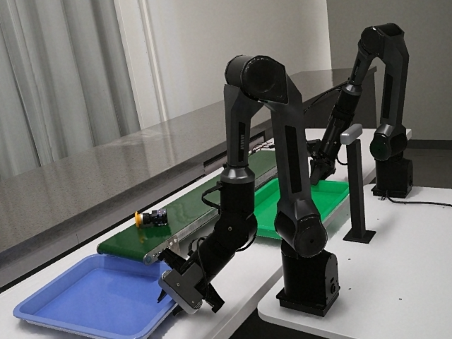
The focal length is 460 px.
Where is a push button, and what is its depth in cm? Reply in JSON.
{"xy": [162, 219], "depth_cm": 110.8}
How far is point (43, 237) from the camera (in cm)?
111.9
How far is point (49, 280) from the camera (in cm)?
107.6
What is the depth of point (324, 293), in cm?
78.8
